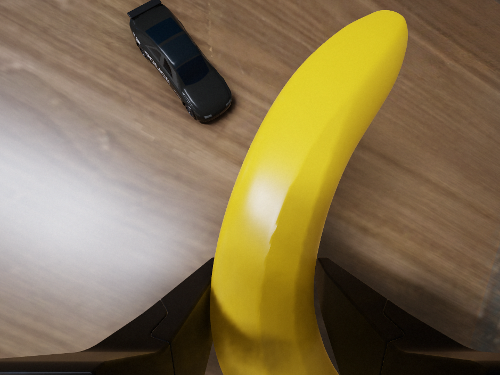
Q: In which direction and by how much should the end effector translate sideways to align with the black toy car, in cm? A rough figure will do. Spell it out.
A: Left by six centimetres
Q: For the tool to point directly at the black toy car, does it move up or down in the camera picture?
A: Up
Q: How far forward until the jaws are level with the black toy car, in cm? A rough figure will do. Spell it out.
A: Eight centimetres
